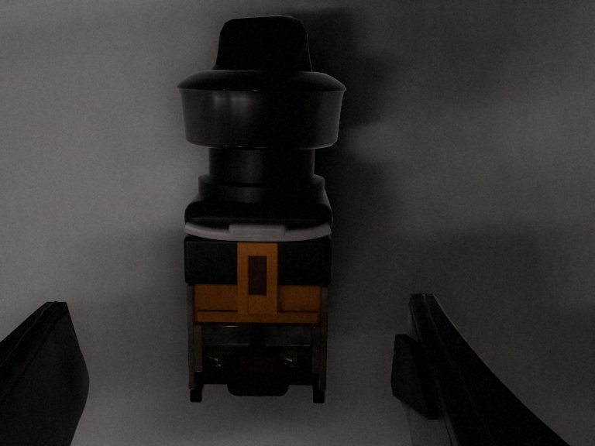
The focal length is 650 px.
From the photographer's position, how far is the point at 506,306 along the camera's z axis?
0.159 meters

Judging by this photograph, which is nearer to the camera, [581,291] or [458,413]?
[458,413]

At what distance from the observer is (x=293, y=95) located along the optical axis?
116mm

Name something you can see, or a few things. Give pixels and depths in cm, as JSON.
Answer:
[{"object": "black rotary knob switch", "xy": [262, 307], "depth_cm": 12.4}]

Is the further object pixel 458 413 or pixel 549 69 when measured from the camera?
pixel 549 69

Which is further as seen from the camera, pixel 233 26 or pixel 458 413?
pixel 233 26

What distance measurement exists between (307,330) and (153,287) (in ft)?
0.158

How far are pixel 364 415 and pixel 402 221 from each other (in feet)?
0.165

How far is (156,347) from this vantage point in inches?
6.30

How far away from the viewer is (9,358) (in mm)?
100

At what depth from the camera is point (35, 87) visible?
14.7 centimetres

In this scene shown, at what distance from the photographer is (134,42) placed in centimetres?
14.6

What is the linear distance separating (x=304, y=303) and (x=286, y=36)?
5.0 centimetres

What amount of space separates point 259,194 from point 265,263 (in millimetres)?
13

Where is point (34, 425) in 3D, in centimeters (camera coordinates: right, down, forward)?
(-4.2, 3.3, 10.5)

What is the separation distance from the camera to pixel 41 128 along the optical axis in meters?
0.149

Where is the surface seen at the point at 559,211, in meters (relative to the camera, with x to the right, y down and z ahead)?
(0.062, -0.003, 0.154)

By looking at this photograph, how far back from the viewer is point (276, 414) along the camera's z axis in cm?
16.4
